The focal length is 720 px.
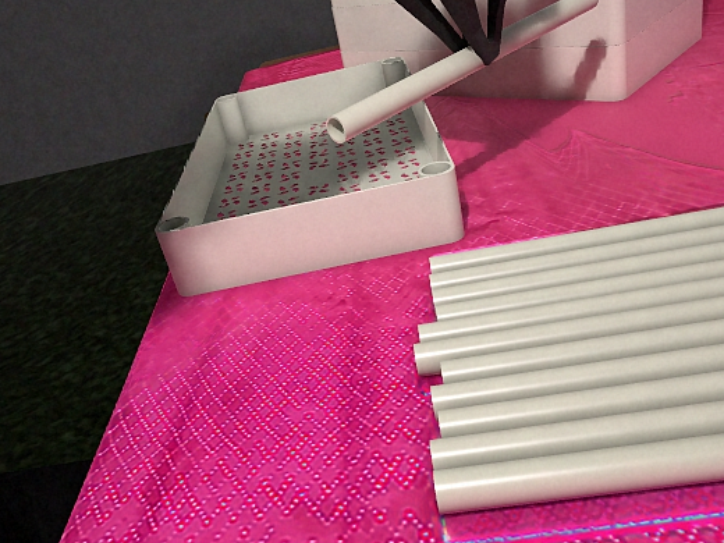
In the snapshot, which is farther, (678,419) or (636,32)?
(636,32)

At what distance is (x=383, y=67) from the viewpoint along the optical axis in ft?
2.56

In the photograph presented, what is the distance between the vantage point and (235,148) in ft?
2.61

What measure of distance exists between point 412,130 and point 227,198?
0.20 metres

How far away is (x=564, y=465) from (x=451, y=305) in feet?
0.44

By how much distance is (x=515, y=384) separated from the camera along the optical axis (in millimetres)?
338

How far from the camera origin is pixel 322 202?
48.5 cm

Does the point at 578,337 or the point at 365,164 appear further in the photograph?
the point at 365,164

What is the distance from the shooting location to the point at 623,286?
39.2 cm

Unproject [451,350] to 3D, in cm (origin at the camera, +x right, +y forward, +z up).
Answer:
(4.6, 37.2, -4.0)

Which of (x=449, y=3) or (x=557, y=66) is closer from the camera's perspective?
(x=449, y=3)

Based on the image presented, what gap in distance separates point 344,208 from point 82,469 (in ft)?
2.99

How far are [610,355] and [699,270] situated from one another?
3.31 inches

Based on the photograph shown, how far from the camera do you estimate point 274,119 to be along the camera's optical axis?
0.82m

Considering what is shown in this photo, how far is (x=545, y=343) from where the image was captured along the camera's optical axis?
367 millimetres

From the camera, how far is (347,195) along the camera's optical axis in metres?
0.48

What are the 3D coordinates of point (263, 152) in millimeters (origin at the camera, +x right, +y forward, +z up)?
(-105, 761, 127)
